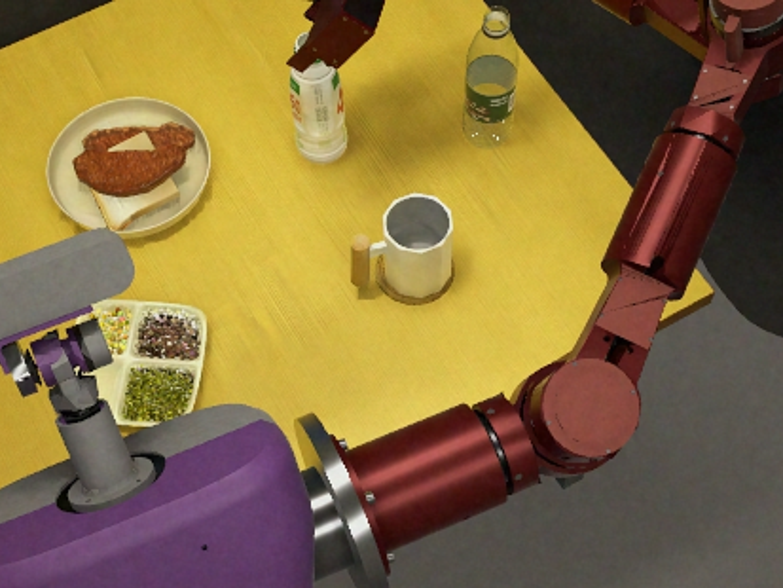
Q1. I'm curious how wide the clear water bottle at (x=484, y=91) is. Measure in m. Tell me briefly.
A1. Around 0.06 m across.

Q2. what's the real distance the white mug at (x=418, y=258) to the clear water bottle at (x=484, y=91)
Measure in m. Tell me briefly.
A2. Estimated: 0.24 m.

